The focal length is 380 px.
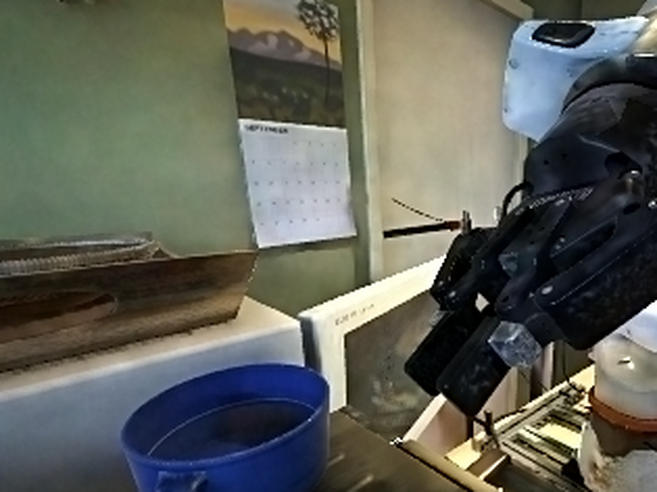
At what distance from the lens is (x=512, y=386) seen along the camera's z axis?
1739 mm

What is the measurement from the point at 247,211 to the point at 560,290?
93.0 centimetres

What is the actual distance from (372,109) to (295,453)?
44.03 inches

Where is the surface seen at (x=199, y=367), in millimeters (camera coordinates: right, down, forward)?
(-98, 102, 326)

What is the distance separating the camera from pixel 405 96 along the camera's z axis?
1280mm

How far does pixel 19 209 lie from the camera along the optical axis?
803mm

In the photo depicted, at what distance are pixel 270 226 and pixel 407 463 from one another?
84.4 centimetres

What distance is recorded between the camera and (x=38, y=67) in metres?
0.814

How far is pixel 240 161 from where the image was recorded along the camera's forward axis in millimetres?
998

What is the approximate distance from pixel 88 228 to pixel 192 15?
48.9 cm

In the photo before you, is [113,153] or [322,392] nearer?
[322,392]

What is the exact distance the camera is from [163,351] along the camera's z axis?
321 mm

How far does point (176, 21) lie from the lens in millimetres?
920

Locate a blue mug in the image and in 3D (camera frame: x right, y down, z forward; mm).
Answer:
[272,420], at (-33, 115, 248)

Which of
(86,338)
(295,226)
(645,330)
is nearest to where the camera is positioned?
(86,338)

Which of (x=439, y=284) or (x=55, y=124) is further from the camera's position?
(x=55, y=124)

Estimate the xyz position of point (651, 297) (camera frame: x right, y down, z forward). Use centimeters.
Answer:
(11.6, 1.8, 11.5)

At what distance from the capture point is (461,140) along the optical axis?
1.444 metres
